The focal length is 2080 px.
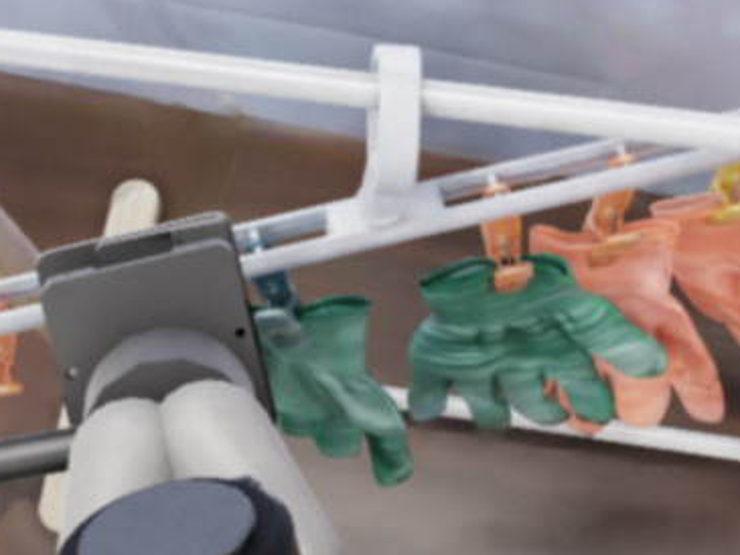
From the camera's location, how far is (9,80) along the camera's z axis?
1.342 metres

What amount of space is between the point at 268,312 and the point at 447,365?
16.7 cm

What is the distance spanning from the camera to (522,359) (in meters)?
0.998

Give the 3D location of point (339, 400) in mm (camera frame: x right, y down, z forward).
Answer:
(-14, 56, 951)

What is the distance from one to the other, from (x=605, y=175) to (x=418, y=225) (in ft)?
0.262

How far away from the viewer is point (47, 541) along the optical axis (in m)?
1.203

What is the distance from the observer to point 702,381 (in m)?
1.022

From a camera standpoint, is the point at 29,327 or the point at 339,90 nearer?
the point at 339,90

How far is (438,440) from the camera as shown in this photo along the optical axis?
1197 mm

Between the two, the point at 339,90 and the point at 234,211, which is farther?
the point at 234,211

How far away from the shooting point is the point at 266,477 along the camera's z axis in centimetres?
60.8

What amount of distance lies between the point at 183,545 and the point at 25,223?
80.2cm

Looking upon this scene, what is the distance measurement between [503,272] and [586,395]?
0.588 ft

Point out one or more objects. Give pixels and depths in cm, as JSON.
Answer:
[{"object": "white plastic hanger", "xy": [396, 128], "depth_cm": 75.6}, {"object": "green glove", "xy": [445, 351], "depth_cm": 97.8}]

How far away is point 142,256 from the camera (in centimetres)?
70.1

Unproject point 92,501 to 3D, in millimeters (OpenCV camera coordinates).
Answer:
(-81, 66, 608)

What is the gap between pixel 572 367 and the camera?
100.1cm
